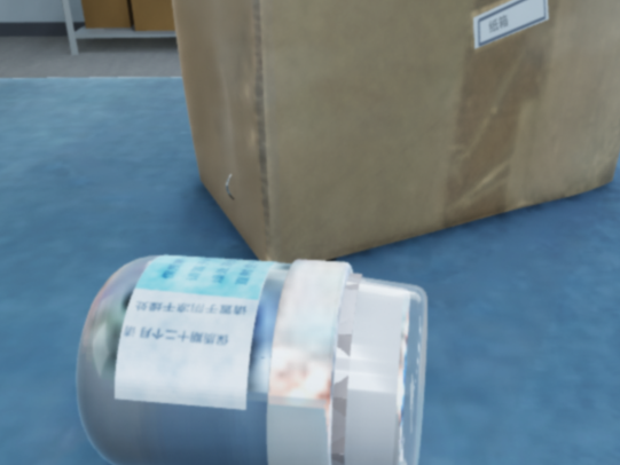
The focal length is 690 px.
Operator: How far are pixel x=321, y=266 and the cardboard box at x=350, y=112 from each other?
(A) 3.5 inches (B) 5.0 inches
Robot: B
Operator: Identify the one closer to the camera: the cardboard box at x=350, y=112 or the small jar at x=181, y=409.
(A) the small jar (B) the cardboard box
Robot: A
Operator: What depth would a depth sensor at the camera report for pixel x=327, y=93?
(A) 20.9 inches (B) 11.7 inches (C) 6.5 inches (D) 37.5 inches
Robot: B
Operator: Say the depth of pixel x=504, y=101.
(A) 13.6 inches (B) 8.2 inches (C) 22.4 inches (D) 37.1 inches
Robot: A
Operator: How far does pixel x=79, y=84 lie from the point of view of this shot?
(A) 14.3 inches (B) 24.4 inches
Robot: B
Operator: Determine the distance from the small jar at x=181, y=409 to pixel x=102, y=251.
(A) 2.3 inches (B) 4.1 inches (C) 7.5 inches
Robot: C
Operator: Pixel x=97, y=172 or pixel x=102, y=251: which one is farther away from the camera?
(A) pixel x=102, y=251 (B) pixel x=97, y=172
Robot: B
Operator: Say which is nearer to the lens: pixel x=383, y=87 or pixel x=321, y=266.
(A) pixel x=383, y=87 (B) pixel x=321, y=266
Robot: B
